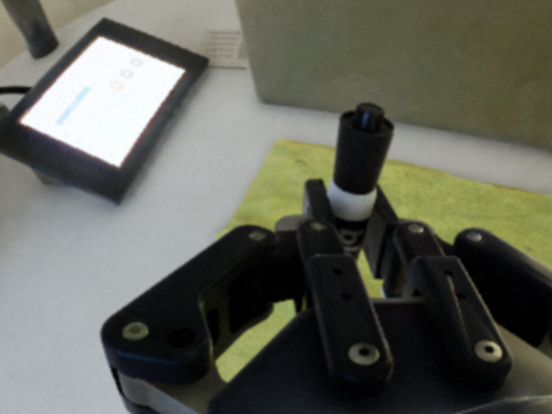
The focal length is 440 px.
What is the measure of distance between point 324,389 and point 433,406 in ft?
0.068

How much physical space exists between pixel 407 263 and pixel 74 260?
17.18 inches

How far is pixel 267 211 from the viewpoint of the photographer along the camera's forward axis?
0.450m

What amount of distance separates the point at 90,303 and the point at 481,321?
1.361ft

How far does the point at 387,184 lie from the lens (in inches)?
17.72

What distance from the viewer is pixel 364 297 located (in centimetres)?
9.0

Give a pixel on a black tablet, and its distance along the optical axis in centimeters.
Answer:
(105, 91), 56.3 centimeters

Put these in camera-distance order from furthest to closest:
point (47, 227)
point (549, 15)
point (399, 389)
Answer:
point (47, 227) → point (549, 15) → point (399, 389)

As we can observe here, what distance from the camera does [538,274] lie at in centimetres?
10.6

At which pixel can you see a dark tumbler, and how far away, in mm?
(23, 8), 760 mm

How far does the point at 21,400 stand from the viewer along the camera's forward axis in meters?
0.354

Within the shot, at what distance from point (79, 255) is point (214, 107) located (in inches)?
10.69

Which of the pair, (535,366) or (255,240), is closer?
(535,366)

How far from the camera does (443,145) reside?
1.575 feet

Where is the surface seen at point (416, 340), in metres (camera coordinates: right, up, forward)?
(0.030, -0.028, 0.087)

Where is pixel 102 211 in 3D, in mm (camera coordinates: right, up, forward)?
(-209, -5, 500)

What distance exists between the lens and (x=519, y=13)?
0.353 metres

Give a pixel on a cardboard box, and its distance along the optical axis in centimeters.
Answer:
[525,20], 35.4 centimeters

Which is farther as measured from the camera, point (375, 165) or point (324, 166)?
point (324, 166)

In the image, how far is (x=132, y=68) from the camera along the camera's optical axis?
1.968ft
